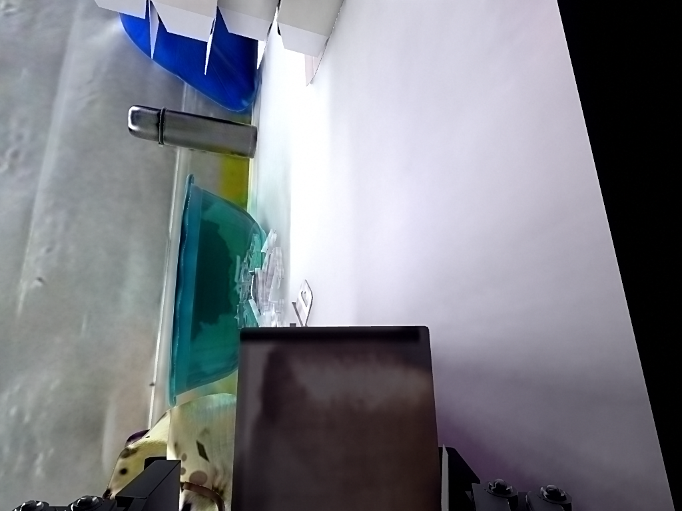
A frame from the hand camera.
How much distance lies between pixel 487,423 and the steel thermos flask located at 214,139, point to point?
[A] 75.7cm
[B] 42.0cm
[A]
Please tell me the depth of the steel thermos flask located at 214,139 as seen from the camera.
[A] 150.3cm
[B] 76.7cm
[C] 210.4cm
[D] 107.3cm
[B]
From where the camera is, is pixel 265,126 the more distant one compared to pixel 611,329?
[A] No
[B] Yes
[B]
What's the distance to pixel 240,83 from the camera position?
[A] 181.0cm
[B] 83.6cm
[B]
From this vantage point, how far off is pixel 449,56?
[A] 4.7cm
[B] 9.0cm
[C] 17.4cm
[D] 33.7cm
[C]
